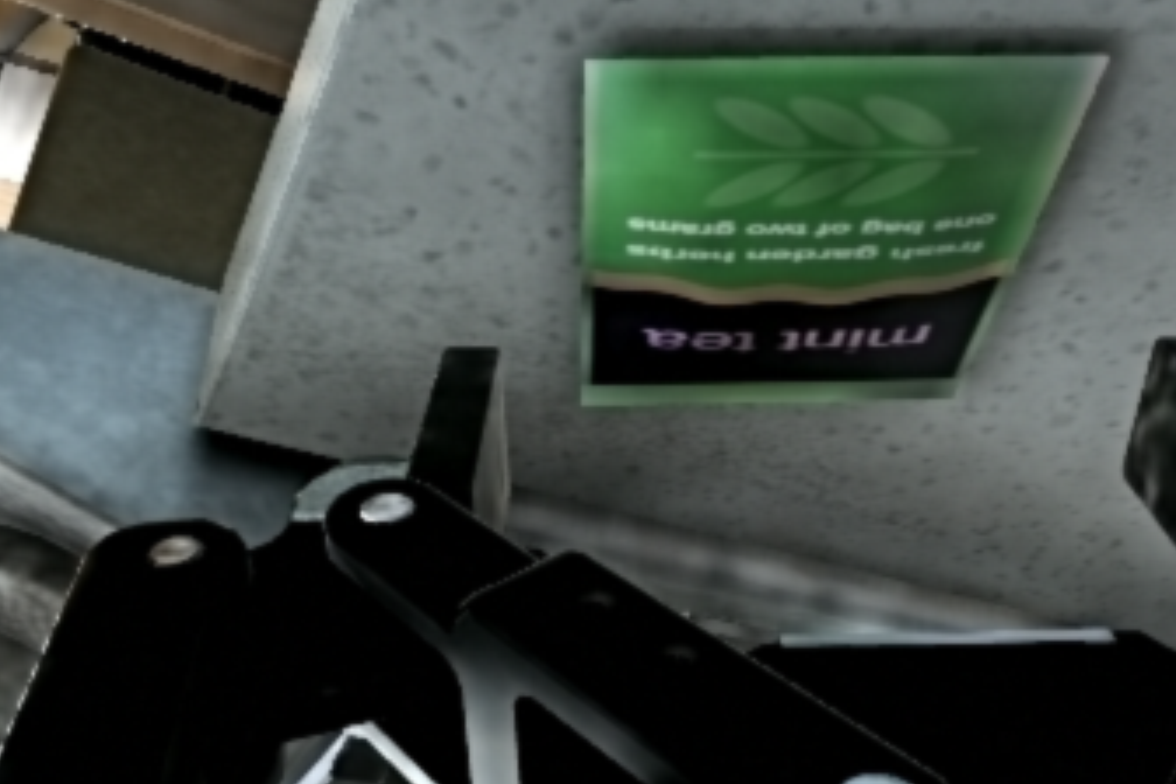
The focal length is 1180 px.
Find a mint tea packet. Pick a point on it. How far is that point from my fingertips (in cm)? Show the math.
Where the fingertips would meet: pixel (799, 372), depth ≈ 17.0 cm
Mint tea packet: pixel (922, 190), depth ≈ 16.8 cm
Ahead = object depth − fingertip depth = 16.8 − 17.0 = -0.2 cm
Right of the fingertips ≈ 1.7 cm
Down from the fingertips ≈ -2.6 cm
Distance = √(ahead² + right² + down²) = √((-0.2)² + 1.7² + (-2.6)²) = 3.1 cm
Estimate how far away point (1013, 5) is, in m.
0.147
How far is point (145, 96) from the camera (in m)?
0.263
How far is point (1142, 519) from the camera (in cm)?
26.2
